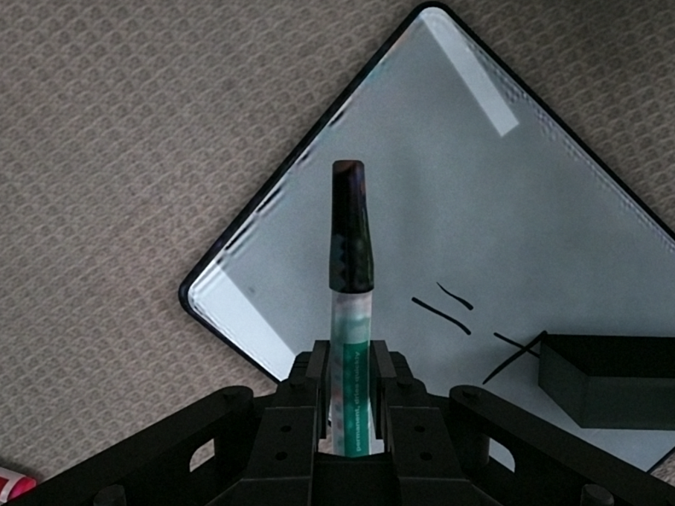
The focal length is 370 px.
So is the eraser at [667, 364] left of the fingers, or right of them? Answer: That's right.
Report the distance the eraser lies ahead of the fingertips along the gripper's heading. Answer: About 3.2 centimeters, forward only.
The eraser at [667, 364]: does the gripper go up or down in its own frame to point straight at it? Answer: Move the gripper down.
